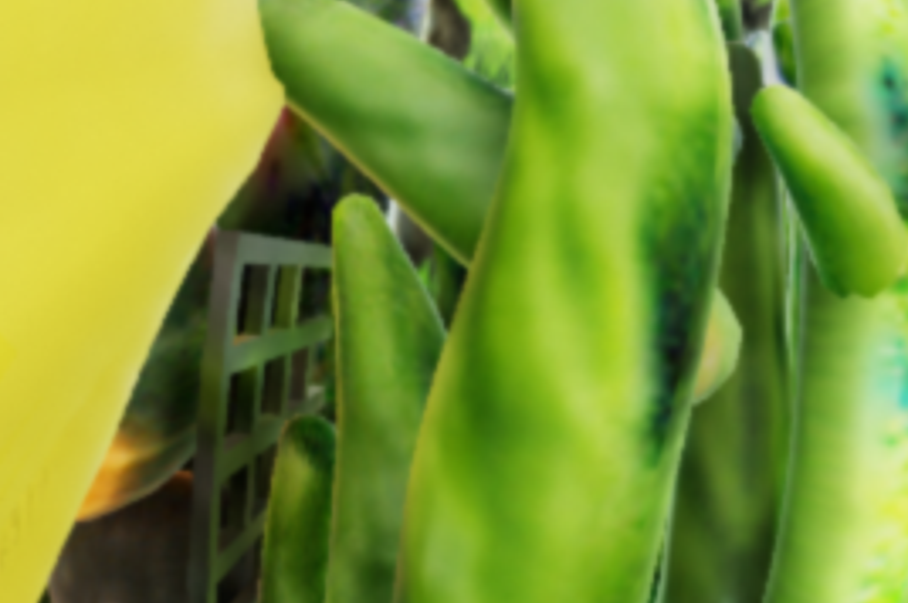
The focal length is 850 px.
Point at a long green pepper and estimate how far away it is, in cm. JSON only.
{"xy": [543, 499], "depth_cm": 9.7}
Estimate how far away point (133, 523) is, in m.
0.203
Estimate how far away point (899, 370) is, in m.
0.111
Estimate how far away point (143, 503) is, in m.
0.207
